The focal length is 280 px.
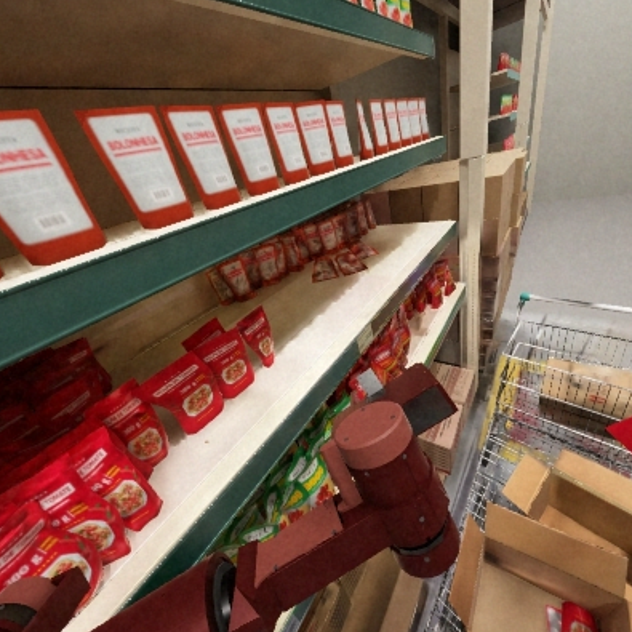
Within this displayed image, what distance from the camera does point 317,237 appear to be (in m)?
1.458

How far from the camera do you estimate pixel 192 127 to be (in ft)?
1.646

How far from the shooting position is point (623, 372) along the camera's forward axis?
1011 millimetres

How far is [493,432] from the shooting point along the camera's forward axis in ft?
4.959

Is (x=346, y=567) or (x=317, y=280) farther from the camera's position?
(x=317, y=280)

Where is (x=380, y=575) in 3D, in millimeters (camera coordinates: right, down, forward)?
(285, 1116, 1251)

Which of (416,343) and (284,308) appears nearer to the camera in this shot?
(284,308)

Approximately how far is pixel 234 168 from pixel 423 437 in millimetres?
1601

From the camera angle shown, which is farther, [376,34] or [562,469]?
[562,469]

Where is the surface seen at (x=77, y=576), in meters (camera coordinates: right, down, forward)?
(-0.234, 0.257, 0.299)

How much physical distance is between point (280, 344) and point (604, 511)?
3.873 ft

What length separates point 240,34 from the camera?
72.6 cm

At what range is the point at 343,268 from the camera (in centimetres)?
124.7

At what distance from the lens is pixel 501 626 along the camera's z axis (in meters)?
0.758

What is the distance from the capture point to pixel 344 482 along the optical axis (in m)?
0.197

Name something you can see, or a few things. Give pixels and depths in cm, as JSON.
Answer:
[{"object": "wire shopping cart", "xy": [495, 448], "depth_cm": 132.6}, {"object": "red sauce pouch", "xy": [112, 544], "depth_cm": 45.1}]

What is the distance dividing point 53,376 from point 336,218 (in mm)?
1266

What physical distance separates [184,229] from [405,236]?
1.279m
